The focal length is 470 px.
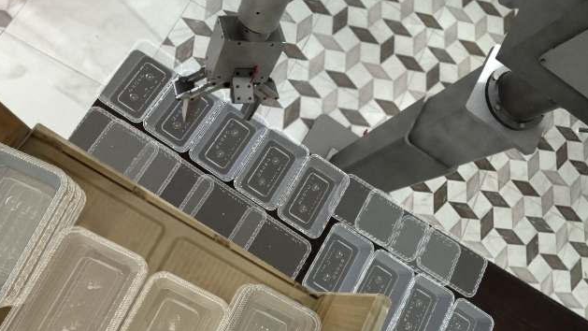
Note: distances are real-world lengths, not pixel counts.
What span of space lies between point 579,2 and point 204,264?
25.33 inches

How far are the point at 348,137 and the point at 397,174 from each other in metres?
0.62

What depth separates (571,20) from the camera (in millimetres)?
615

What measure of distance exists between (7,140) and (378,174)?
994 mm

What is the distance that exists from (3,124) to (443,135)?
2.737 ft

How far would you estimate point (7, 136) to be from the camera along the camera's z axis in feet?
2.18

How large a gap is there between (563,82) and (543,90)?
0.123 ft

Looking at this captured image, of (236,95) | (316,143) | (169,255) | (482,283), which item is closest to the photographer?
(236,95)

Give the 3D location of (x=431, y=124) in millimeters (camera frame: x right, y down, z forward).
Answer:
(309, -92, 1050)

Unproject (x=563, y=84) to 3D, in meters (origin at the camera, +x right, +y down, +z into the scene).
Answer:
(0.415, -0.125, 0.719)

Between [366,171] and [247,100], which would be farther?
[366,171]

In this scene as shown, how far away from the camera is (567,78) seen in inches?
27.44

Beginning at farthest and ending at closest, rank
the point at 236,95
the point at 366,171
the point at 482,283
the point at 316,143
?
the point at 316,143 → the point at 366,171 → the point at 482,283 → the point at 236,95

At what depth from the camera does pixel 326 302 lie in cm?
72.0

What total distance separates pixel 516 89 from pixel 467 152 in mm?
230

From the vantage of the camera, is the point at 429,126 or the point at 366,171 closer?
the point at 429,126

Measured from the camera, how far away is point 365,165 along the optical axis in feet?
4.59

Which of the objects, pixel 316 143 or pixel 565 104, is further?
pixel 316 143

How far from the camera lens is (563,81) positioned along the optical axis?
714mm

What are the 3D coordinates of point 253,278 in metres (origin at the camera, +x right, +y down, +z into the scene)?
(-0.065, 0.183, 0.758)

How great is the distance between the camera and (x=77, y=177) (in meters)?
0.72

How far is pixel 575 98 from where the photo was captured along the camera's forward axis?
2.396 feet

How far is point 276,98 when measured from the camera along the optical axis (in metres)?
0.70
